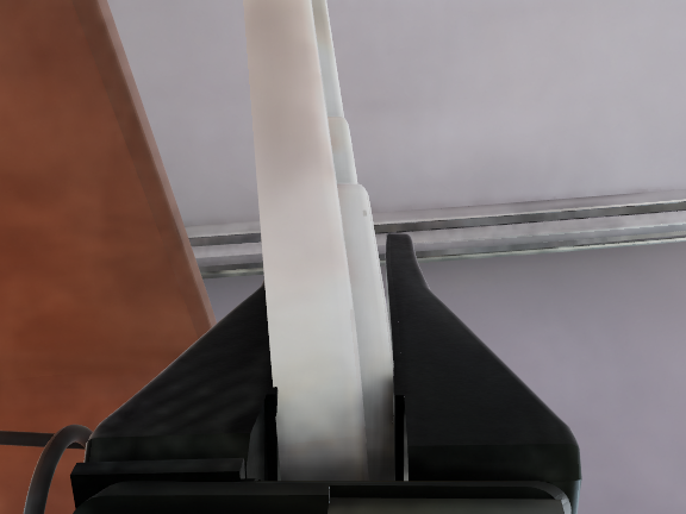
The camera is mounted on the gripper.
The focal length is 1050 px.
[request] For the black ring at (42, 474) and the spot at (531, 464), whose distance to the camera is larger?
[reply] The black ring at (42, 474)
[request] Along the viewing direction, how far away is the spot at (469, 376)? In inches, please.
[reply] 5.9 inches
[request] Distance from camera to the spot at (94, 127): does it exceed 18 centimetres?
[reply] Yes
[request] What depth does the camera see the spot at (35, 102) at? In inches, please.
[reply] 13.4 inches
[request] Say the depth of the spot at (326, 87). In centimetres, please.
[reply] 20.9 centimetres
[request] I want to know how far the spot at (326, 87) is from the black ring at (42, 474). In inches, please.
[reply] 5.8 inches
